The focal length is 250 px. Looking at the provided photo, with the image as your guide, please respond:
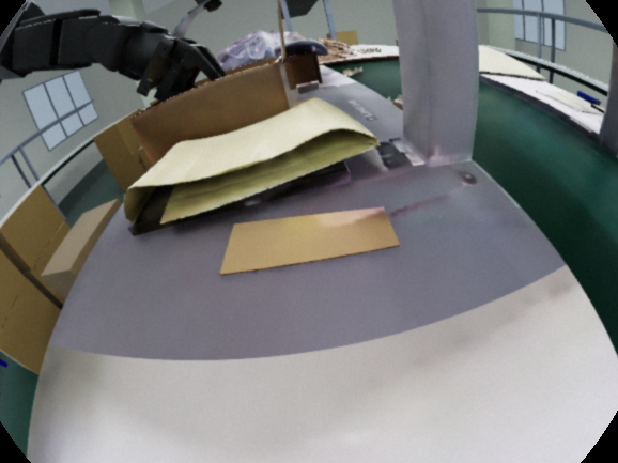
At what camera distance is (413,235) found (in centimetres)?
11.0

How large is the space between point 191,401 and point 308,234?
92 millimetres

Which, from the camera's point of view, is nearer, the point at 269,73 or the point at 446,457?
the point at 446,457

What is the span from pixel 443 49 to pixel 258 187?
0.446 feet

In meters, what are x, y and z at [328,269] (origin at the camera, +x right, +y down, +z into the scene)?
(0.009, 0.017, 0.106)

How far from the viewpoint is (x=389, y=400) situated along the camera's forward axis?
63 millimetres

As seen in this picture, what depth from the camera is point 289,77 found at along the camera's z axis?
401mm

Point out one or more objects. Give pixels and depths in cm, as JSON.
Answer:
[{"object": "grey metal beam", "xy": [430, 36], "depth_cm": 9.3}, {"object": "folded yellow paper", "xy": [250, 171], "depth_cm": 15.8}]

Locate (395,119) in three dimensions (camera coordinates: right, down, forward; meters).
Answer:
(0.086, -0.111, 0.220)

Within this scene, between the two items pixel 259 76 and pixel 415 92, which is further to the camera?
pixel 259 76

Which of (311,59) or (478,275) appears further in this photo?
(311,59)

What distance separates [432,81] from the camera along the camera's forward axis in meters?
0.11

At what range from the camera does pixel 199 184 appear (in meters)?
0.16

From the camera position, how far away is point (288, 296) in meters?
0.10

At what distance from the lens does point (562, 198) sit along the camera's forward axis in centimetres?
11.8

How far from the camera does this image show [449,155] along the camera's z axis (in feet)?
0.47

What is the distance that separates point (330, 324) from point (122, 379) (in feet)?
0.33

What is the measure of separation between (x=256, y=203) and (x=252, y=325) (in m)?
0.08
